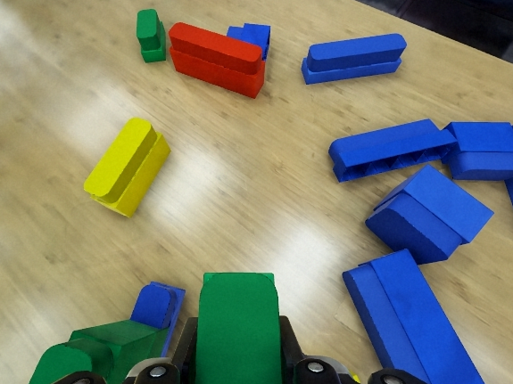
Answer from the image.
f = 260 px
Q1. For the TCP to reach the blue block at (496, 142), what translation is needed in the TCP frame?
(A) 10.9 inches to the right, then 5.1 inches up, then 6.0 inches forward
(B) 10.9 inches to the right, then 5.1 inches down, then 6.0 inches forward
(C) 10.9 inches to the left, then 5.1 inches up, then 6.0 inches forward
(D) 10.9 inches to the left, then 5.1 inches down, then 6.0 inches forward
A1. A

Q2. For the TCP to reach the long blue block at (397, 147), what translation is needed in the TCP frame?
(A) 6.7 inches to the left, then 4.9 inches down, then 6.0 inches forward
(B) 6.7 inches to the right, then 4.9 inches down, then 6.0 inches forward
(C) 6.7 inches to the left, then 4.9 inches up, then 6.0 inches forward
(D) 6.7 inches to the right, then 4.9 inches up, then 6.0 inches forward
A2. D

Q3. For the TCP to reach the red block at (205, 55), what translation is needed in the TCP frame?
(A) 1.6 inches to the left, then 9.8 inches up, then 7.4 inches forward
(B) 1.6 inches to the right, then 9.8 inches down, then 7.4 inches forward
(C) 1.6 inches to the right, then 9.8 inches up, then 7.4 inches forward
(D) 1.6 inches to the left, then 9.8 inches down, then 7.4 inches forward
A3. A

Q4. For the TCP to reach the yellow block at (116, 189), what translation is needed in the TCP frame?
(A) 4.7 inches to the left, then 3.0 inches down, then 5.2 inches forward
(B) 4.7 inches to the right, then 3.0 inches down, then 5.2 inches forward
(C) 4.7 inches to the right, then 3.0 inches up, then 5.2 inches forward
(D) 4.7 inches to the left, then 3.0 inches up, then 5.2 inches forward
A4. D

